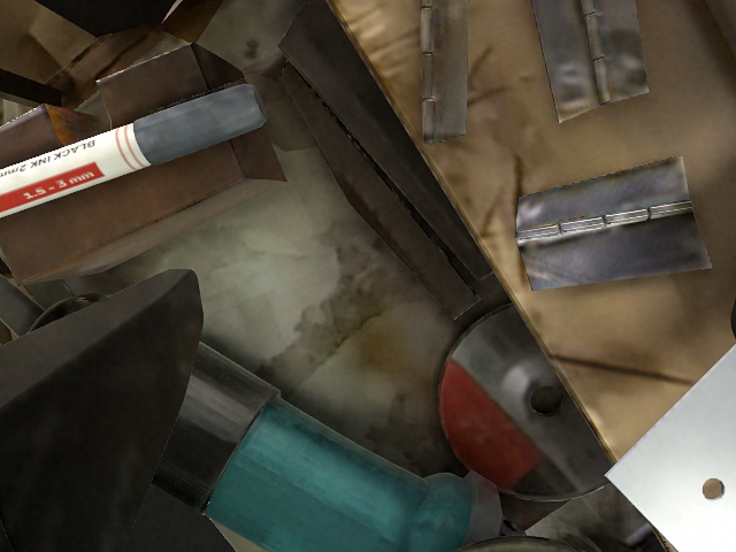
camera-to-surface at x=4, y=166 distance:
27 centimetres
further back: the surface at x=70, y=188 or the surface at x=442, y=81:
the surface at x=70, y=188
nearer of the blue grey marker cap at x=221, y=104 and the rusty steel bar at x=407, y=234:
the blue grey marker cap
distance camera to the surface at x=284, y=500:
28 centimetres
